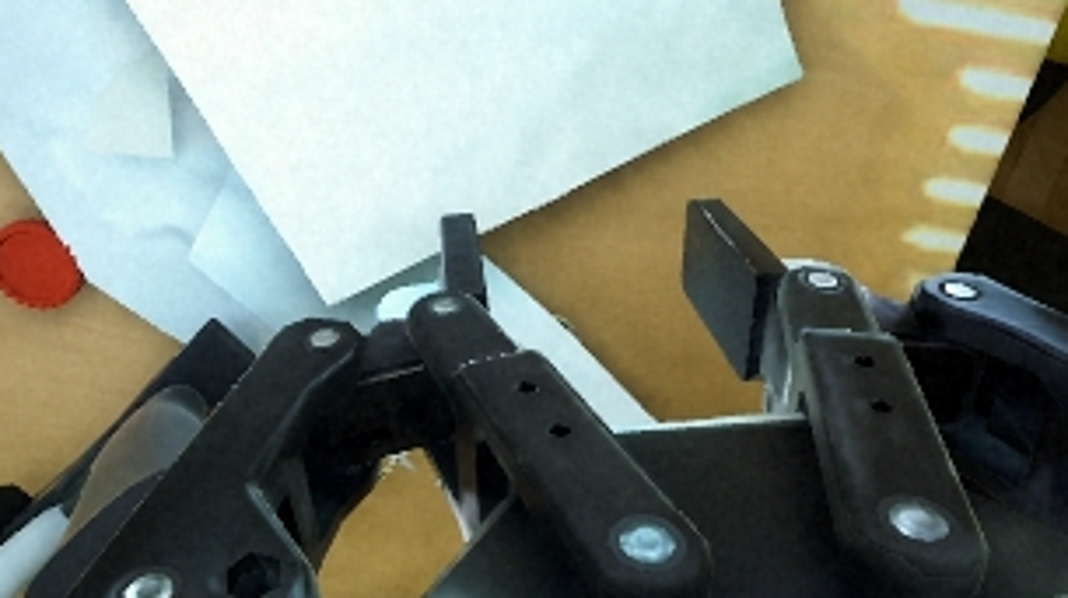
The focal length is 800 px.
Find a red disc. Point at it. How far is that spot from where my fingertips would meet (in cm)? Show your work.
Where the fingertips would meet: at (577, 241), depth ≈ 17.2 cm
Red disc: at (15, 250), depth ≈ 27.3 cm
Ahead = object depth - fingertip depth = 27.3 - 17.2 = 10.1 cm
Right of the fingertips ≈ -17.6 cm
Down from the fingertips ≈ -0.1 cm
Total distance = √(ahead² + right² + down²) = √(10.1² + (-17.6)² + (-0.1)²) = 20.3 cm
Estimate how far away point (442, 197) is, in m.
0.244
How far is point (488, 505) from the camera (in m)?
0.106
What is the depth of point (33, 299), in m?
0.279
